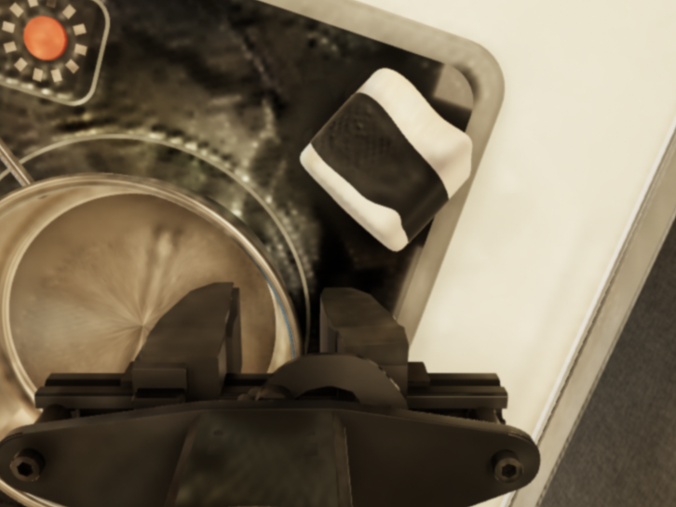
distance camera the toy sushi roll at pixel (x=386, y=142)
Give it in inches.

6.4

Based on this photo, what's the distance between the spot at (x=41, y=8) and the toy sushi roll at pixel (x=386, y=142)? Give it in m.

0.101

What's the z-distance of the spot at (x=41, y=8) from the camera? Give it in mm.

186

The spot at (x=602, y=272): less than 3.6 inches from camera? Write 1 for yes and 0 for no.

0

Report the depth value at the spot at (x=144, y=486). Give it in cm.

13.2

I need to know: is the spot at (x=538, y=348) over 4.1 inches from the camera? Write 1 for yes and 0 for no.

1

